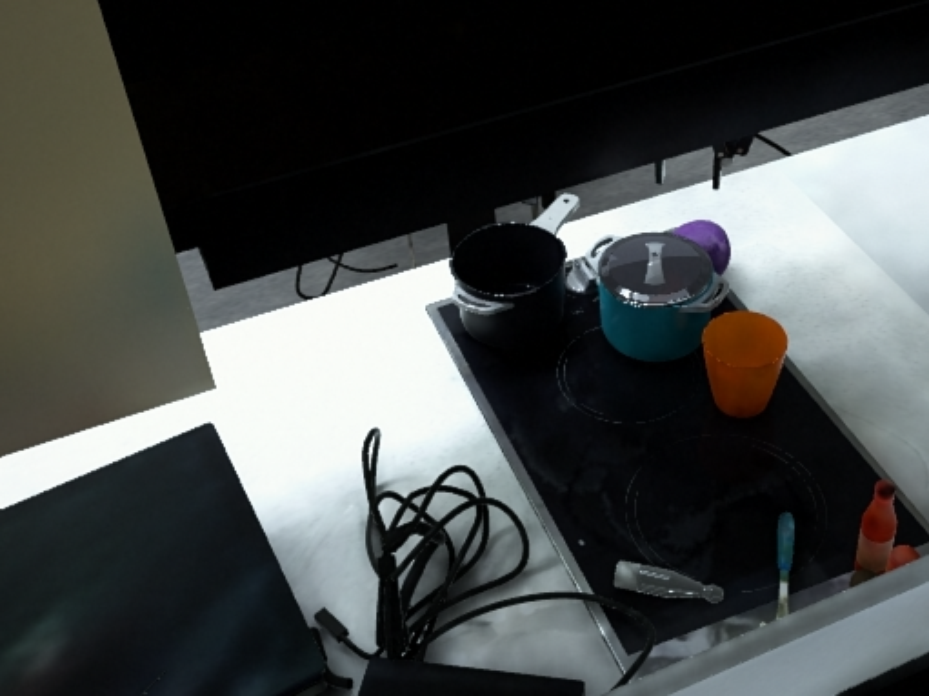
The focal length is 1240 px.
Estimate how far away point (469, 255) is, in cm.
128.0
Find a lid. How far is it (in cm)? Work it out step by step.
Location: (657, 277)
Edge pixels: (598, 270), (712, 270)
Size in pixels = 712 - 598 = 114 px
Real size ≈ 11.0 cm
Distance = focal length · real size / size in pixels = 1240 · 11.0 / 114 = 119.6 cm
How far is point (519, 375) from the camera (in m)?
1.225
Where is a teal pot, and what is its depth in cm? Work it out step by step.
Location: (637, 326)
Edge pixels: (602, 322), (710, 313)
Size in pixels = √((710 - 602)² + (322 - 313)²) = 108 px
Real size ≈ 10.7 cm
Distance = focal length · real size / size in pixels = 1240 · 10.7 / 108 = 122.9 cm
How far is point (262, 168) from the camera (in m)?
0.492
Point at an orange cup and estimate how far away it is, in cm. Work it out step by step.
Location: (740, 364)
Edge pixels: (744, 310), (744, 417)
Size in pixels = 417 - 310 = 107 px
Real size ≈ 10.0 cm
Distance = focal length · real size / size in pixels = 1240 · 10.0 / 107 = 115.9 cm
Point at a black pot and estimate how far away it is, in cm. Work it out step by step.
Location: (529, 262)
Edge pixels: (451, 258), (565, 275)
Size in pixels = √((565 - 451)² + (275 - 258)²) = 115 px
Real size ≈ 11.8 cm
Distance = focal length · real size / size in pixels = 1240 · 11.8 / 115 = 127.2 cm
